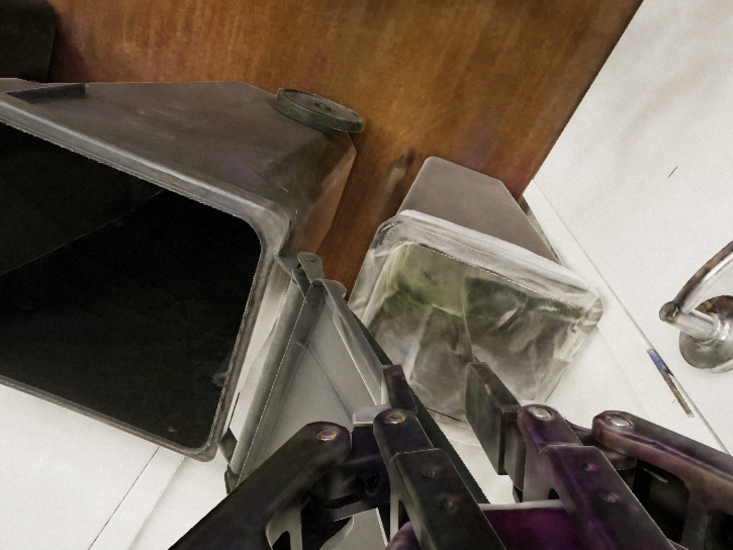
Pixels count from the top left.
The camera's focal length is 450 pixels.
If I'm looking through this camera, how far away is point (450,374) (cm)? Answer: I'd estimate 93.9cm.
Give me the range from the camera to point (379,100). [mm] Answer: That's 1269mm.
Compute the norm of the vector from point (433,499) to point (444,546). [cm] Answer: My estimate is 1.1cm.
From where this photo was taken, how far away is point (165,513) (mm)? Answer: About 805mm.
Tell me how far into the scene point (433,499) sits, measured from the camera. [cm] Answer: 8.2cm, roughly.
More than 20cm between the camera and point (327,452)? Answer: No
